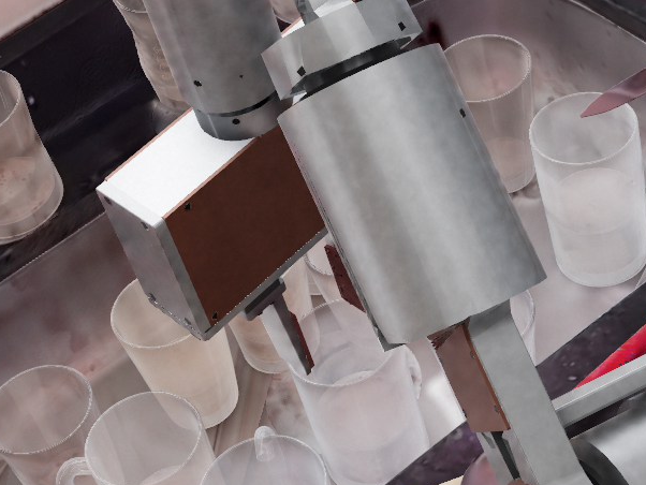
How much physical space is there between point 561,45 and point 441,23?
9.1 centimetres

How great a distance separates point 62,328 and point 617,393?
62.3 centimetres

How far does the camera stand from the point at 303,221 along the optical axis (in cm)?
85.1

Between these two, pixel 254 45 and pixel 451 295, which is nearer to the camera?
pixel 451 295

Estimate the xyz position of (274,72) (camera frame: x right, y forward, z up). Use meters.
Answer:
(-0.020, 0.714, 0.068)

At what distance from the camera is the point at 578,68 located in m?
1.321

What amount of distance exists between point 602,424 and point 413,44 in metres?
0.653

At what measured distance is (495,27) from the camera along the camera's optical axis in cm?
134.1

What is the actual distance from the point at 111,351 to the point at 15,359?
0.230 feet

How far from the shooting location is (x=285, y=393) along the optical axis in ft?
3.993

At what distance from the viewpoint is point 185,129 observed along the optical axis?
81.9 cm

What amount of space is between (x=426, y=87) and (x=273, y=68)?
0.211 ft

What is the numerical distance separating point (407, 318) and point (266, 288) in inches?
6.86

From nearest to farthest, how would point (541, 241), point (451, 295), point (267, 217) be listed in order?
point (451, 295)
point (267, 217)
point (541, 241)

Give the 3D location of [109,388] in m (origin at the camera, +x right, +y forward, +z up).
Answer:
(-0.150, 1.257, -0.103)

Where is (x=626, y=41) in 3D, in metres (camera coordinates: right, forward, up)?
(0.213, 1.253, 0.142)

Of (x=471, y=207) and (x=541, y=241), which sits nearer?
(x=471, y=207)

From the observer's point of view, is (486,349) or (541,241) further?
(541,241)

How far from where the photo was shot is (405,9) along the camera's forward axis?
70.9cm

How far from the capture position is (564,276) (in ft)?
4.053

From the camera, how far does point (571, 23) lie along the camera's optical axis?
4.258 feet

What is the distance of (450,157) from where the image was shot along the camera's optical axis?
0.688m

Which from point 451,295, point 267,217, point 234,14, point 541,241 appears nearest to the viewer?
point 451,295
